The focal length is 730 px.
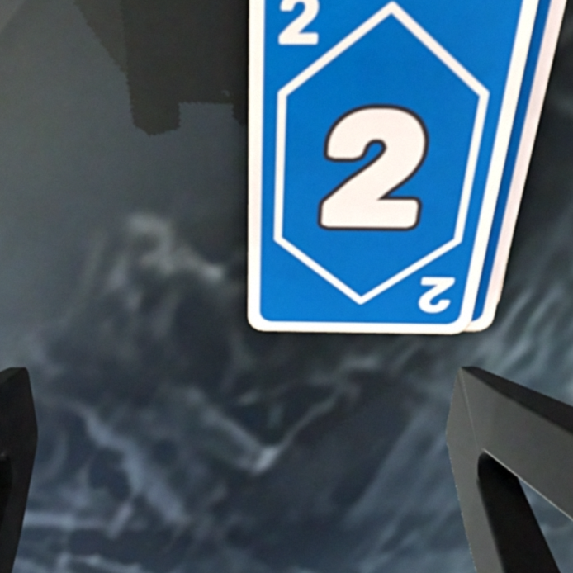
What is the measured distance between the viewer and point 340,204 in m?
0.171

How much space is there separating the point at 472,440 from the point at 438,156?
0.248 ft

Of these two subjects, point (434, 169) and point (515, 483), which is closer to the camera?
point (515, 483)

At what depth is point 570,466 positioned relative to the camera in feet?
0.269

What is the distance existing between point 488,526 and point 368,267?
0.085 metres

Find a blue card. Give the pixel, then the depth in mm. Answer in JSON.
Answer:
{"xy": [390, 187], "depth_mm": 169}

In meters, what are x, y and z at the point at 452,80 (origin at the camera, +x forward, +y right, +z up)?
(0.158, 0.034, 0.042)

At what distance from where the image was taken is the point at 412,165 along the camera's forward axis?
16.7cm

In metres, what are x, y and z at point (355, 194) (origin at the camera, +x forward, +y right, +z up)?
(0.170, 0.015, 0.021)

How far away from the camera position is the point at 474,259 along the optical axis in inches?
7.06

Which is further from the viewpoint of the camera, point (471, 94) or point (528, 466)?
point (471, 94)

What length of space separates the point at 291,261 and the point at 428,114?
0.045 meters

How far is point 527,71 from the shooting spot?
160mm

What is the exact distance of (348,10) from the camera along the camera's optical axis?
0.150m

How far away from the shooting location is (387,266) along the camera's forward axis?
18.0 cm

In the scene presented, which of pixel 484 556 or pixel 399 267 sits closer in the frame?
pixel 484 556

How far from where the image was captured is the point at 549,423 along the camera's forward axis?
0.284ft
